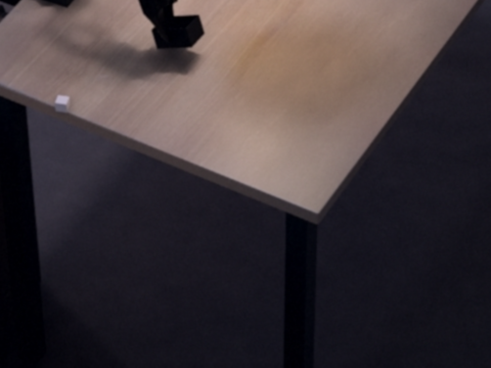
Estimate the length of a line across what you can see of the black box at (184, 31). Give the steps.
True size ~ 8.9 cm
Opposite edges: (151, 33), (204, 30)
Apparent size = sqrt((204 - 151)**2 + (33 - 30)**2) = 53 px
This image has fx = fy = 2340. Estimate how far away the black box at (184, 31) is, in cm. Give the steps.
Depth = focal length * true size / apparent size = 2340 * 8.9 / 53 = 392.9 cm
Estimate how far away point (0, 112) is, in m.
4.056
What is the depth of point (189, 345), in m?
4.505
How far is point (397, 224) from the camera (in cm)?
473.2
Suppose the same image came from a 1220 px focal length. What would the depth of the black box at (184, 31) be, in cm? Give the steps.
Depth = focal length * true size / apparent size = 1220 * 8.9 / 53 = 204.9 cm
